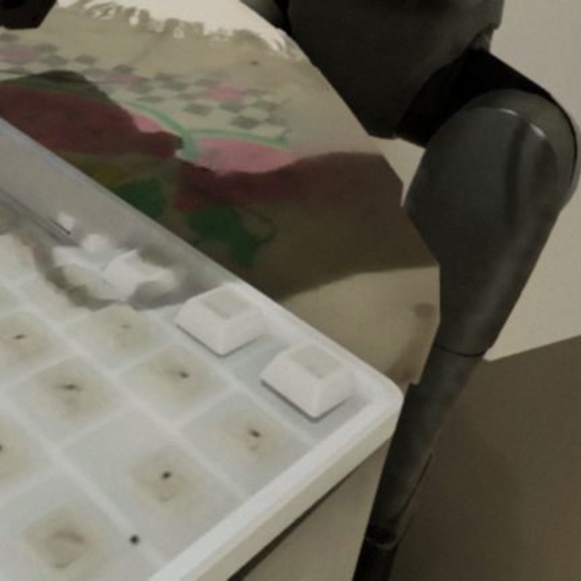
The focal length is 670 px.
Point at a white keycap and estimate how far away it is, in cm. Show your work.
Pixel: (217, 319)
Edge pixels: (193, 297), (251, 340)
Apparent span = √((251 - 193)² + (340 - 297)²) = 72 px
Actual span ≈ 1.7 cm
Distance = focal length · actual span / apparent span = 670 · 1.7 / 72 = 15.8 cm
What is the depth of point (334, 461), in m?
0.128
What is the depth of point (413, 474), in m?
0.532
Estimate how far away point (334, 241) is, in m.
0.207
